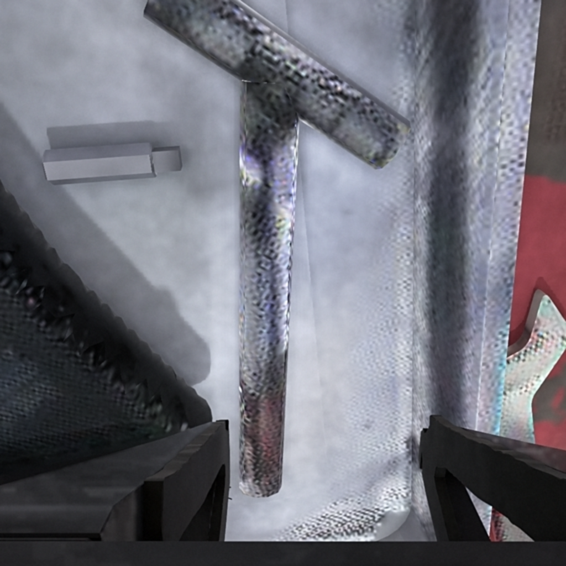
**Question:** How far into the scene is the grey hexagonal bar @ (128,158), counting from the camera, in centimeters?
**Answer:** 16.5 cm

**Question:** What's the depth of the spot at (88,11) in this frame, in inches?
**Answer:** 6.2 in

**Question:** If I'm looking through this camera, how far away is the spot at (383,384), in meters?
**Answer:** 0.225 m

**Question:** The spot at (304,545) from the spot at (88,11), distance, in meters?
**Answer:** 0.158 m

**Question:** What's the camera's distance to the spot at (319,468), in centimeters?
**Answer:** 24.1 cm

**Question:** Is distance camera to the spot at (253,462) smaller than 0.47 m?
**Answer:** Yes

